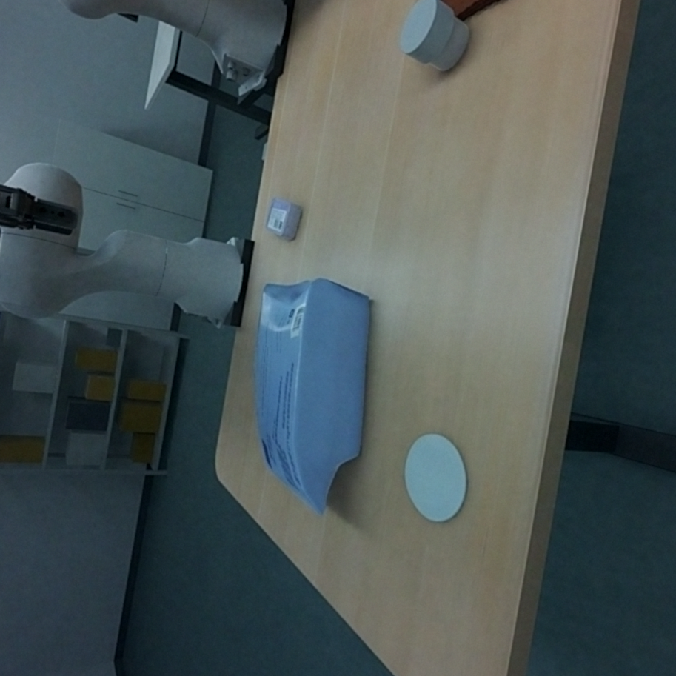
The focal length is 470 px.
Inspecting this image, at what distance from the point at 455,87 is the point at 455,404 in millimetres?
325

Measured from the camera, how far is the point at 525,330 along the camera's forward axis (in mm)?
379

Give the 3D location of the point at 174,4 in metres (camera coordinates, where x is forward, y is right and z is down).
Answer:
(0.844, -0.288, -0.587)

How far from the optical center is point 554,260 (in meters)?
0.368

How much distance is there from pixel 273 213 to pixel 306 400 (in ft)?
1.388

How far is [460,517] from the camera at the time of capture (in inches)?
15.84

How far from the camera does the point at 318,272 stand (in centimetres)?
68.6

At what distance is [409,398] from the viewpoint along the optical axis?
1.578 feet

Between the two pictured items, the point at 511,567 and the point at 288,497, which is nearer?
the point at 511,567

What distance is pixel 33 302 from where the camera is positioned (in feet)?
2.470

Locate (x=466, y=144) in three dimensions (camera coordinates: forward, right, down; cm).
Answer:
(47.0, 12.5, -18.8)

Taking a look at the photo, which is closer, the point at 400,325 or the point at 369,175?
the point at 400,325

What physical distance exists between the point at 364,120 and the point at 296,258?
0.225 meters

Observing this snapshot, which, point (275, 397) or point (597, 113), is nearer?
point (597, 113)

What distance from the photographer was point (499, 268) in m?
0.411

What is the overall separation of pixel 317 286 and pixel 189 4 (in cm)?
67.9

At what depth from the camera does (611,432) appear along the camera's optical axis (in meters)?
0.982
